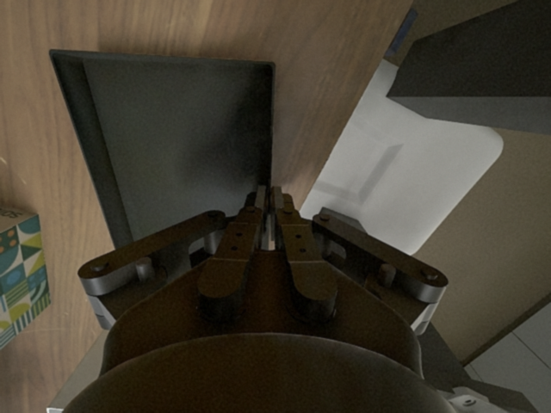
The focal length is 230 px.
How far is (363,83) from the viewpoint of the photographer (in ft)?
0.504

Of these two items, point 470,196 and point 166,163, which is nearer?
point 166,163

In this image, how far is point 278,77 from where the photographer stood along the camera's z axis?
0.151 meters

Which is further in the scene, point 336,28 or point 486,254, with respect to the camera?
point 486,254

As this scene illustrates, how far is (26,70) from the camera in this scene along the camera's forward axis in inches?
5.75

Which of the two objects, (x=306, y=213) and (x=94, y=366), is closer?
(x=94, y=366)

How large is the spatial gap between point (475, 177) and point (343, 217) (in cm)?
44.2

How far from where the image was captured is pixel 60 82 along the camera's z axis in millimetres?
117

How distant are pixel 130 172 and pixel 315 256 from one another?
14.8cm

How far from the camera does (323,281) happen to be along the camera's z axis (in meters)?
0.063

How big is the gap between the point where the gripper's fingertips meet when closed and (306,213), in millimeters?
624

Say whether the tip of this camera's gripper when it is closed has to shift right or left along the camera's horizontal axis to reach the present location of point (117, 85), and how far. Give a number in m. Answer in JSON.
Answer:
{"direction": "left", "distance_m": 0.090}

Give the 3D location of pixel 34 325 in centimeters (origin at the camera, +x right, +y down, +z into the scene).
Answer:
(-26.8, 13.2, 25.1)

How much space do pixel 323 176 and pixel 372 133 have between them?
0.627ft

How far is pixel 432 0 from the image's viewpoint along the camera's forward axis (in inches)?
32.29

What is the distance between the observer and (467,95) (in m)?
0.362

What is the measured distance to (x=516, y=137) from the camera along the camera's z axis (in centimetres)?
104.7

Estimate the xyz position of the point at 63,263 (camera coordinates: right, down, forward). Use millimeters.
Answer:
(-201, 54, 214)

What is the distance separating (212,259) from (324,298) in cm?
3.5

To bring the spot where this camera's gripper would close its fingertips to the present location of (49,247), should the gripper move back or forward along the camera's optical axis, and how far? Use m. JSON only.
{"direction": "forward", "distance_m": 0.050}

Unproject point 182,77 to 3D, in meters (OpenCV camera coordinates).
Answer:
(-0.055, -0.077, 0.134)

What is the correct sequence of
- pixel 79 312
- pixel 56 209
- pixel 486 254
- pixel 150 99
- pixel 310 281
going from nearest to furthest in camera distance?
pixel 310 281 → pixel 150 99 → pixel 56 209 → pixel 79 312 → pixel 486 254

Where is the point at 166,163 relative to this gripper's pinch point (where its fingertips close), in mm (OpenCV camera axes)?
(-71, -28, 1)

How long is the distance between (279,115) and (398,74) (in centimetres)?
60.7

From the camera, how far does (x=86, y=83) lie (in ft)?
0.436

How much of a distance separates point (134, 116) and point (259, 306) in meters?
0.144

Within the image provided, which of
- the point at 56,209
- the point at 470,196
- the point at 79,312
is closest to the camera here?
the point at 56,209
